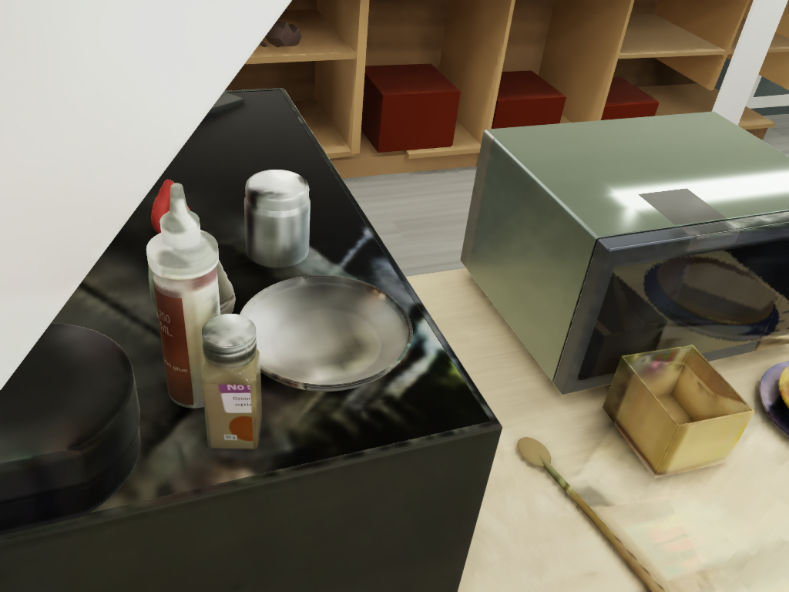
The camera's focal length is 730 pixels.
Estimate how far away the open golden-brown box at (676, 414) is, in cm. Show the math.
Real size ≈ 21.6 cm
Edge pixels: (621, 356), (721, 463)
Size in pixels = √((721 - 621)² + (463 - 356)²) = 146 px
Depth = focal length · real size / size in pixels = 730 · 21.6 / 146 = 108.0 cm
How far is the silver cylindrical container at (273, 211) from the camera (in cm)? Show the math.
Real size ≈ 9.2 cm
Edge pixels: (277, 169), (277, 268)
Size in pixels = 268 - 169 = 99 px
Depth = focal length · real size / size in pixels = 730 · 9.2 / 99 = 67.8 cm
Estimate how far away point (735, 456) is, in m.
1.121
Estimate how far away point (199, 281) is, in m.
0.479
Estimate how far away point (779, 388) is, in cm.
120.2
